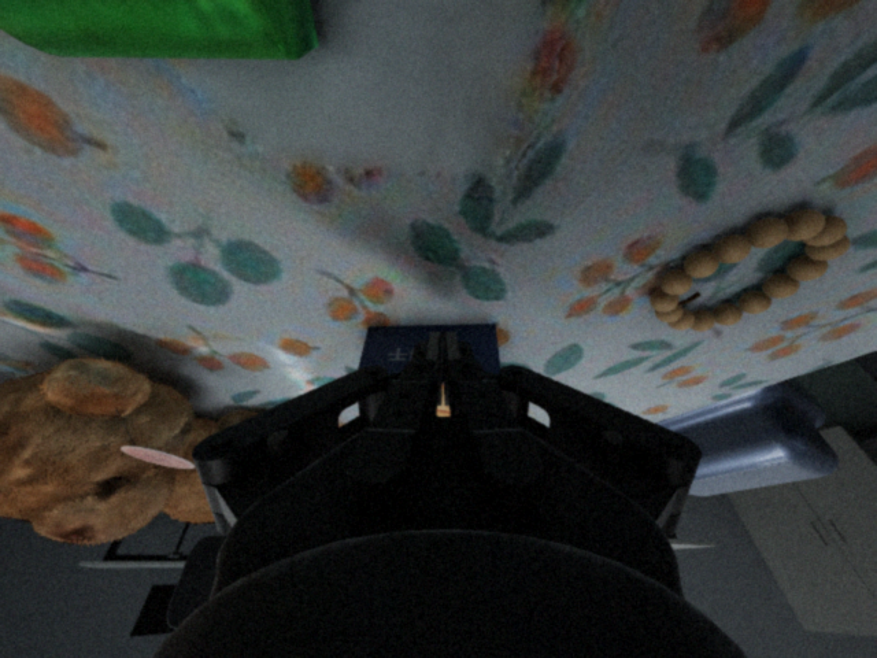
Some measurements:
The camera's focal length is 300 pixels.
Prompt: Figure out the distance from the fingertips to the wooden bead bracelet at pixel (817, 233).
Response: 0.187 m

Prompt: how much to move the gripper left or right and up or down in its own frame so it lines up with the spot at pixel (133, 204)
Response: 0.144 m to the left, 0.072 m up

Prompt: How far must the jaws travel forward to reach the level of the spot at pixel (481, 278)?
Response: 0.036 m

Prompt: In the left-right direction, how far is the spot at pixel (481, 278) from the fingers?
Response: 0.023 m to the right

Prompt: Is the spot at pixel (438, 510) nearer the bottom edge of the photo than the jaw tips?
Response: yes

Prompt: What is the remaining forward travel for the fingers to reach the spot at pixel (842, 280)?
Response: 0.044 m

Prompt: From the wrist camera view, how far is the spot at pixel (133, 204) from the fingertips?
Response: 0.161 m

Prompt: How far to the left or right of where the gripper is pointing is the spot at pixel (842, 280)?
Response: 0.245 m to the right

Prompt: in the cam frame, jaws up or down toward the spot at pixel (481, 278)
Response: up

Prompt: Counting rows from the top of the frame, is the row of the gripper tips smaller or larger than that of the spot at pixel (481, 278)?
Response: larger

